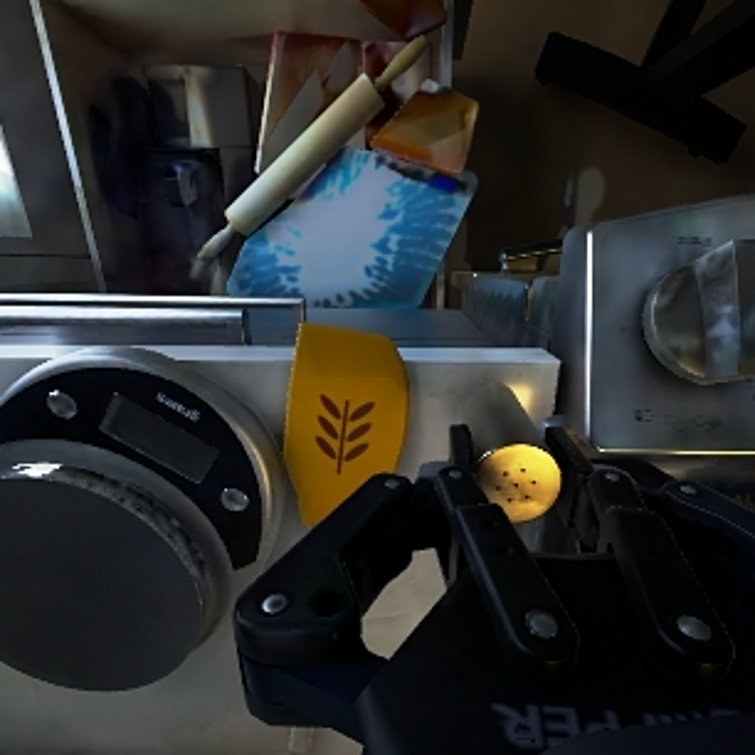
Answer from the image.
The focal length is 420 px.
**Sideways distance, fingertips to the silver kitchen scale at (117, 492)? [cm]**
18.1 cm left

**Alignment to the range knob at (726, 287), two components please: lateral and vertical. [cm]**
8.5 cm right, 6.1 cm up

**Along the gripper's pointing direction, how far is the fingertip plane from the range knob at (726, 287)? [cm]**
approximately 2.0 cm

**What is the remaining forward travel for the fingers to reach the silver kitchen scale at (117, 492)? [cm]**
approximately 2.0 cm

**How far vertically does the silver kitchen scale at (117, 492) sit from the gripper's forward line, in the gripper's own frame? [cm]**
3.5 cm down

